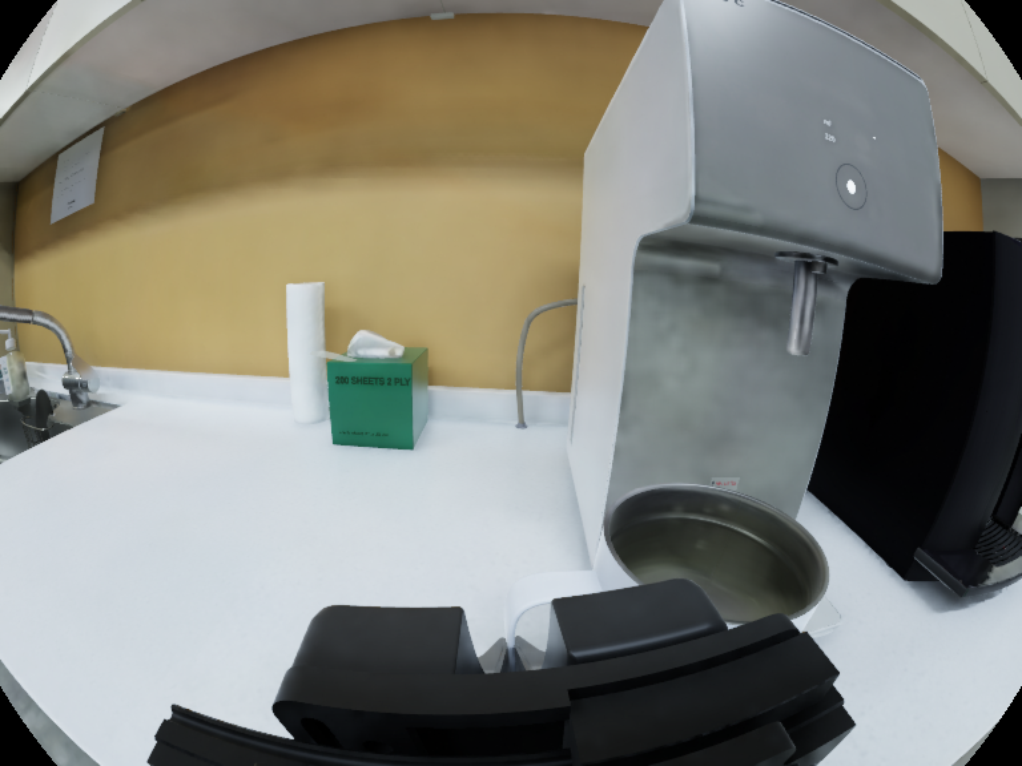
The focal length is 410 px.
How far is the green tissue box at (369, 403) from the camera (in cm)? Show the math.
True size ≈ 15.5 cm
Endpoints: (369, 329), (369, 446)
Size in the image = 446 - 329 = 117 px
Distance = focal length × true size / size in the image = 410 × 15.5 / 117 = 54.3 cm
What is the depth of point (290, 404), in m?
0.651
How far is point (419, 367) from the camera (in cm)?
54.5
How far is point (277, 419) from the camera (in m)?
0.590
